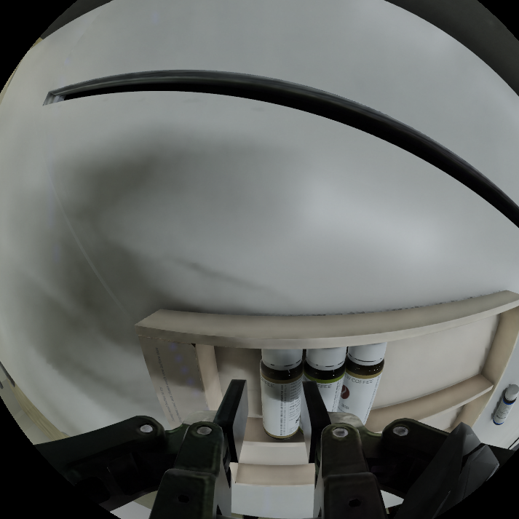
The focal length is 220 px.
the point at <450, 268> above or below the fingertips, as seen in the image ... above
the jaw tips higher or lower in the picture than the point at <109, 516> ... higher
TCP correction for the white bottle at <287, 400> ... right by 0.7 cm, down by 0.8 cm
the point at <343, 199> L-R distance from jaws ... right by 3.7 cm
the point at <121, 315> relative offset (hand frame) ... left by 10.9 cm, up by 2.8 cm, forward by 2.9 cm
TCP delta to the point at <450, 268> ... right by 11.9 cm, up by 6.1 cm, forward by 1.8 cm
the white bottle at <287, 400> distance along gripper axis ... 0.8 cm
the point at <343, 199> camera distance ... 11.2 cm
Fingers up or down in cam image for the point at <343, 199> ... up
